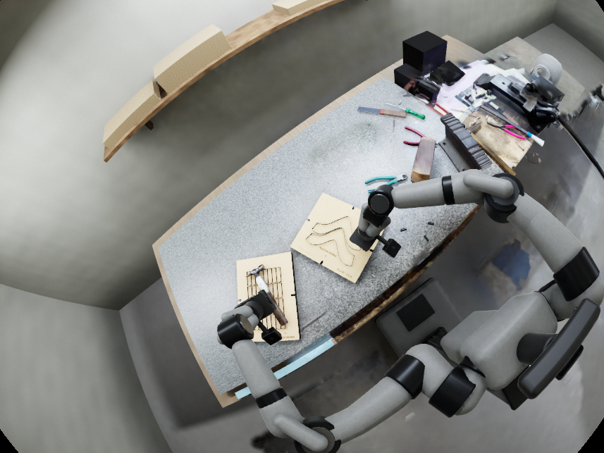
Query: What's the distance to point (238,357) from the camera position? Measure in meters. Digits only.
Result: 0.450
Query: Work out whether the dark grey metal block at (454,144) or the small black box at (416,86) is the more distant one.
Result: small black box
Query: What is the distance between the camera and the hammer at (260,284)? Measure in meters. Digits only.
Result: 0.851
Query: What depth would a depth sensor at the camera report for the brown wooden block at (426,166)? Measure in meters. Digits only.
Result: 0.780
